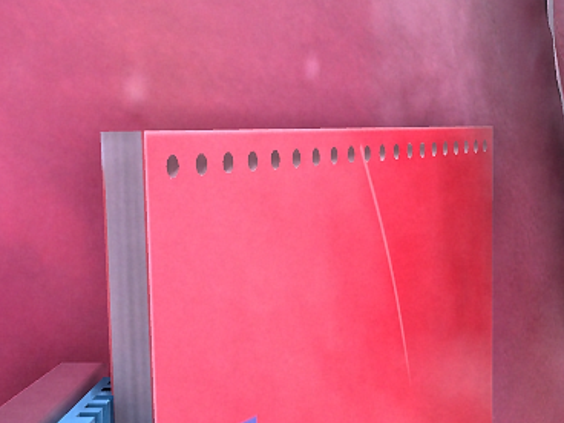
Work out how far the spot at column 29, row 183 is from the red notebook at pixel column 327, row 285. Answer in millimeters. ~47 mm
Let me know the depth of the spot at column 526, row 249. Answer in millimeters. It's roughly 268 mm from the lens.
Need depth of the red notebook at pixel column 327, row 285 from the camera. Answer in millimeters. Looks like 165 mm.
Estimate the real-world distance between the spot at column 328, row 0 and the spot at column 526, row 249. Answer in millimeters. I'd say 100 mm.
